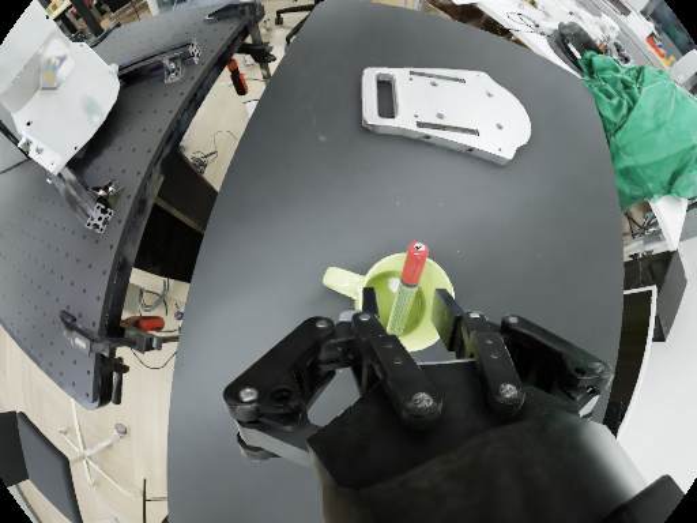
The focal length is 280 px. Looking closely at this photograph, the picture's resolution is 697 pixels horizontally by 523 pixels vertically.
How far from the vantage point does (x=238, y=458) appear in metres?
0.287

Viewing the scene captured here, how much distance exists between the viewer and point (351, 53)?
404 millimetres

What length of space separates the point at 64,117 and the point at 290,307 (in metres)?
0.378

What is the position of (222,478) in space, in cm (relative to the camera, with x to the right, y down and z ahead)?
(-17.2, 29.7, 27.9)

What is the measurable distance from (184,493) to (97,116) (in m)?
0.534

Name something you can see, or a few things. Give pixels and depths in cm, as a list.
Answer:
- silver metal plate (478, 108): 36.4 cm
- marker (404, 294): 25.0 cm

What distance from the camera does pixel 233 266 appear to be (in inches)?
13.11

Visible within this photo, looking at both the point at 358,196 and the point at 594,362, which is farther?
the point at 358,196

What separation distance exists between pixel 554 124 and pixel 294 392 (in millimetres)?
597

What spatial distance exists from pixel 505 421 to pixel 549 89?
661 mm

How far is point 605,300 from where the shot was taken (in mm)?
333

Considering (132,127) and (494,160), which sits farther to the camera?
(494,160)

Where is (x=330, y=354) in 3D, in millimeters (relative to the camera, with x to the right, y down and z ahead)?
(-8, 39, 113)

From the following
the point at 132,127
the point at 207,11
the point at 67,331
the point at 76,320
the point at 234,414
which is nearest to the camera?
the point at 234,414

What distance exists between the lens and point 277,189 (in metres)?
0.352

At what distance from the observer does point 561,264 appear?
0.342 m

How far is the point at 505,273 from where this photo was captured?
1.109 feet

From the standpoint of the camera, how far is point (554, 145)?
38.2 cm
